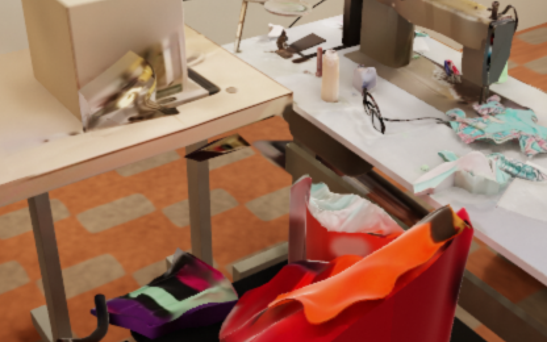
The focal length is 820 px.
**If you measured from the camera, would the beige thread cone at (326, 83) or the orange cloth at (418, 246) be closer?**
the orange cloth

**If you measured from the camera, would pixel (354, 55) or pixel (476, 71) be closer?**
pixel (476, 71)

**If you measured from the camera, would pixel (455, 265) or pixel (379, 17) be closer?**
pixel (455, 265)

